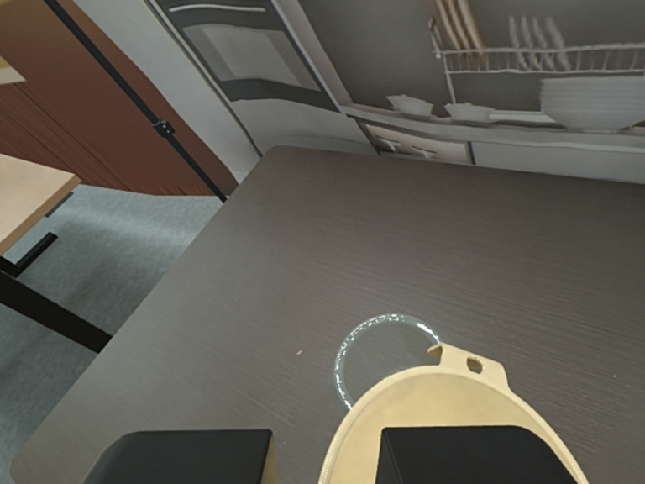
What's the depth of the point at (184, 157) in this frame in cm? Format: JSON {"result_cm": 109.3}
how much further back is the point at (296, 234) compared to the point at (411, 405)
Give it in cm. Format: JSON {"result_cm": 45.2}
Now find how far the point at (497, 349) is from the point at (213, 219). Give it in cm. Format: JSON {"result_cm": 53.8}
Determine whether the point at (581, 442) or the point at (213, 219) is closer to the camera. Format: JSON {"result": "point at (581, 442)"}
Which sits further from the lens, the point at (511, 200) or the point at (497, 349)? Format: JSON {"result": "point at (511, 200)"}
